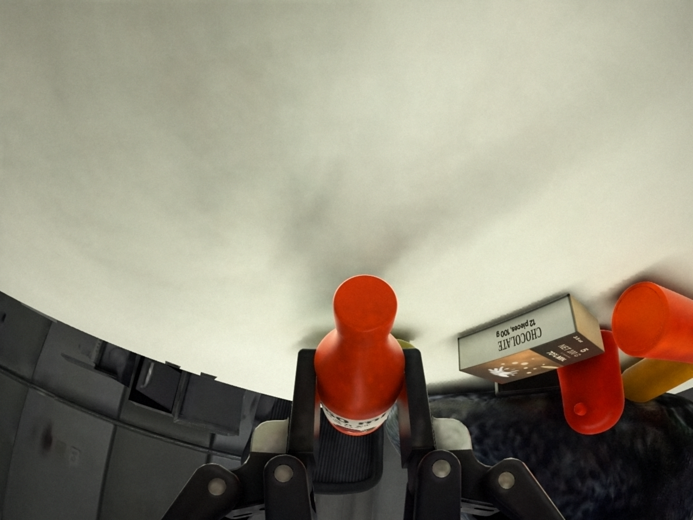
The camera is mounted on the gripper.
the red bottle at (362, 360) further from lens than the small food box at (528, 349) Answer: no
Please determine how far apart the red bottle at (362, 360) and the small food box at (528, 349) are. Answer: around 112 millimeters
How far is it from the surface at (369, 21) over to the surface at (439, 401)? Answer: around 290 millimeters
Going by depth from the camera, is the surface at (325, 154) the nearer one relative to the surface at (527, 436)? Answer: yes
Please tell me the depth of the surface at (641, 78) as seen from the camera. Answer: around 61 millimeters
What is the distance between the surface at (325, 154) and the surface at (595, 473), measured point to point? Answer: around 258 millimeters
